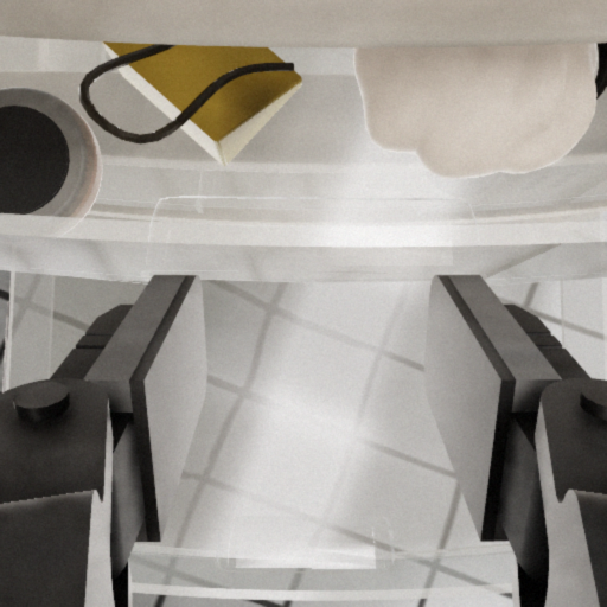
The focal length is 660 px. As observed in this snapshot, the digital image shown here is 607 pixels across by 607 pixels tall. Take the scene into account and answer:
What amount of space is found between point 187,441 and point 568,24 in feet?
0.245

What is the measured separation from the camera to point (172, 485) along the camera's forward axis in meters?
0.085

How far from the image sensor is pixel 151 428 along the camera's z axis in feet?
0.242

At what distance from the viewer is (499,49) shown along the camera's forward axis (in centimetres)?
10.6

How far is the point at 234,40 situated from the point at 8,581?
67 millimetres

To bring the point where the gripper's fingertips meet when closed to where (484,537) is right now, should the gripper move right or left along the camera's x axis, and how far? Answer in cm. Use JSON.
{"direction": "right", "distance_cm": 2.0}

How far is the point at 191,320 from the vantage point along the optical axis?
0.320ft

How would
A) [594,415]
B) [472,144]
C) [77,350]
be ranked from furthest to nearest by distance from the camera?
1. [472,144]
2. [77,350]
3. [594,415]

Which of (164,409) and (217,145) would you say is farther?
(217,145)

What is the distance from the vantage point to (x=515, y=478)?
0.233ft

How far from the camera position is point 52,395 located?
0.063 meters

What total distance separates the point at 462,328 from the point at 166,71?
0.071 meters

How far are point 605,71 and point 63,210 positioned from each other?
0.100 m

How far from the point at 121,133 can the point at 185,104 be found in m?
0.014

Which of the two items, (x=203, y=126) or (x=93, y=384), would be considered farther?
(x=203, y=126)

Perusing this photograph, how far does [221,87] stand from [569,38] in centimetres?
6.1

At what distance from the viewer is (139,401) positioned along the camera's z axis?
0.072 meters

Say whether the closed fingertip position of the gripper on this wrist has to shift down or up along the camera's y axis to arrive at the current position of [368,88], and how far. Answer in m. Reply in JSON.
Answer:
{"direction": "up", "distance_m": 0.045}

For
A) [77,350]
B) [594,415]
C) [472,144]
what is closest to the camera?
[594,415]

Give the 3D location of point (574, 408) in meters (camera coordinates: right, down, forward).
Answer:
(0.026, 0.010, 0.063)

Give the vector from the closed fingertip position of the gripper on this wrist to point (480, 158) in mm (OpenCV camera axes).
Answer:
(28, -31, 9)

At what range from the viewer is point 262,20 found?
0.254 feet

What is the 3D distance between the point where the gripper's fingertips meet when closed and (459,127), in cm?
4.4

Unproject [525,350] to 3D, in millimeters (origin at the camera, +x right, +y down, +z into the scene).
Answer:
(26, 5, 77)

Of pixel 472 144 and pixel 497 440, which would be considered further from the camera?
pixel 472 144

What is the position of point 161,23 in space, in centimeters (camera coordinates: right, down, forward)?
(-1.7, -3.3, 7.8)

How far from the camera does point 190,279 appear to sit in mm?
100
